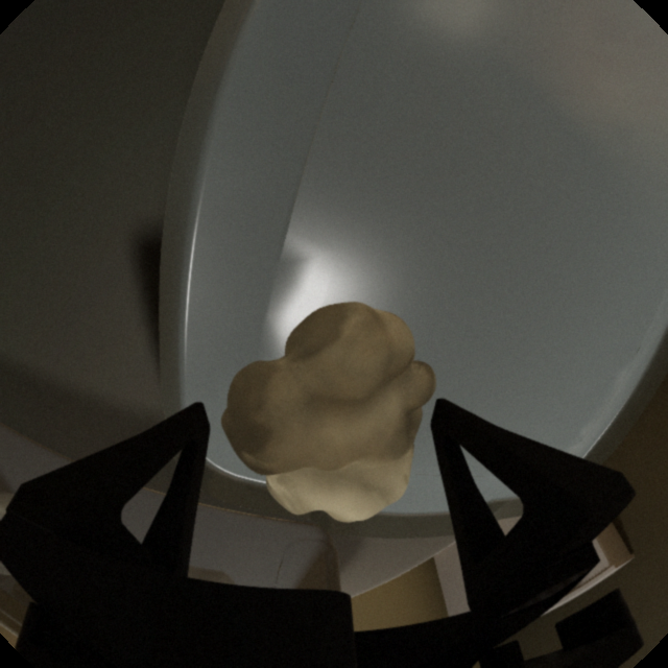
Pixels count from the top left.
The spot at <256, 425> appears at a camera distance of 7.6 cm.
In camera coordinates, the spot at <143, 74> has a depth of 6.5 cm.
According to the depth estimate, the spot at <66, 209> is 8.3 cm from the camera.
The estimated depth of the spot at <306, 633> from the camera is 2.5 cm.
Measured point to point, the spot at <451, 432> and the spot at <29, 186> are 19.8 cm apart.
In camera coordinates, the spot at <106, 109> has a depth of 6.9 cm.
